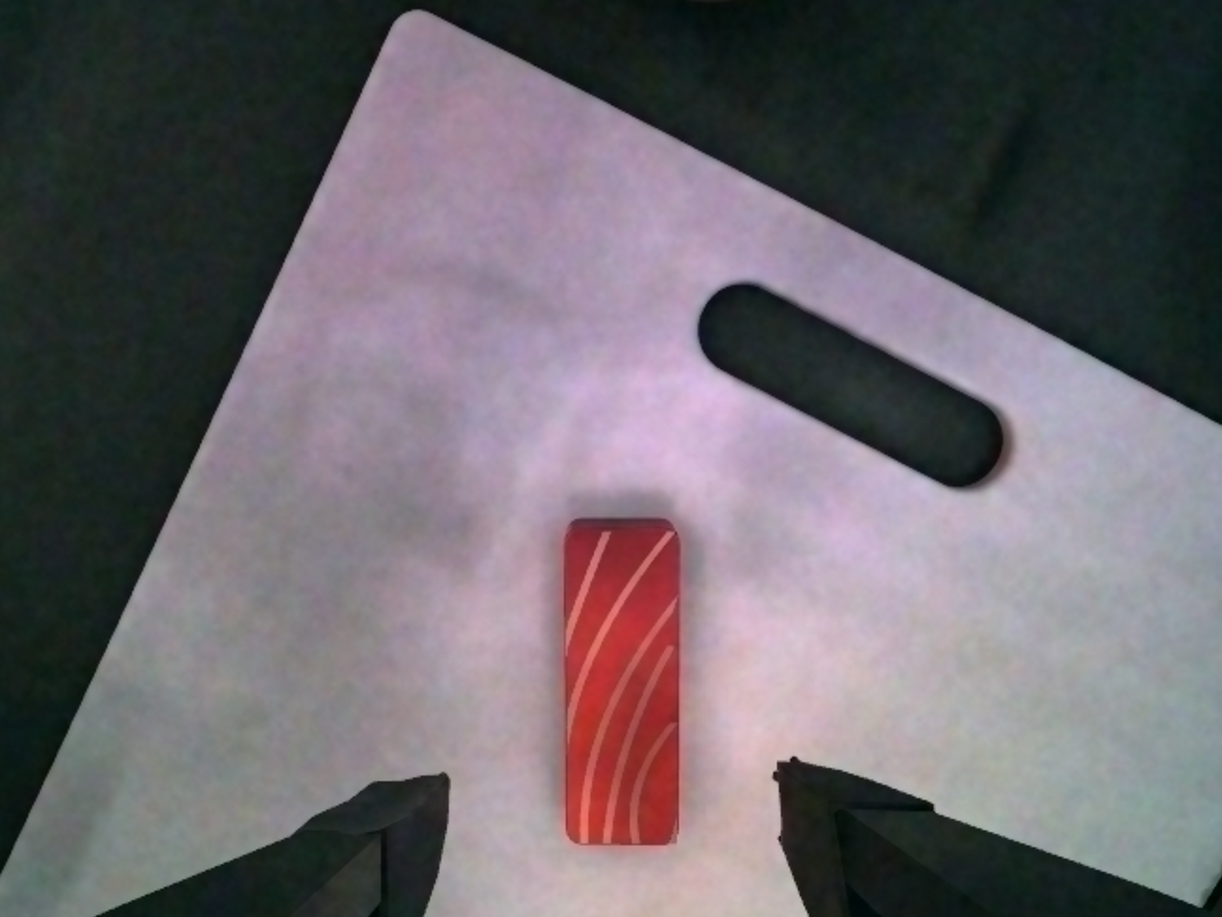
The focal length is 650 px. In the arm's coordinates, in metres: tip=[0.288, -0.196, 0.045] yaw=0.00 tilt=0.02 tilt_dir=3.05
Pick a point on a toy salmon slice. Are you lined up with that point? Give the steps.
Toy salmon slice: at (632, 634)
Spot straight below the gripper: (608, 693)
Error right in the picture ≈ 0.005 m
Error up in the picture ≈ 0.014 m
Picture right, in the arm's axes = (cos(yaw), sin(yaw)) = (cos(0.00), sin(0.00)) = (1.000, 0.000)
Picture up, in the arm's axes = (-sin(yaw), cos(yaw)) = (0.000, 1.000)
Move = error right · picture right + error up · picture up = 0.005 · (1.000, 0.000) + 0.014 · (0.000, 1.000) = (0.005, 0.014) m
New position = tip + move = (0.288, -0.196) + (0.005, 0.014) = (0.293, -0.182) m
Distance to move = √(0.005² + 0.014²) = 0.015 m
Lined up (within 0.02 m)? 0.015 < 0.02, so yes
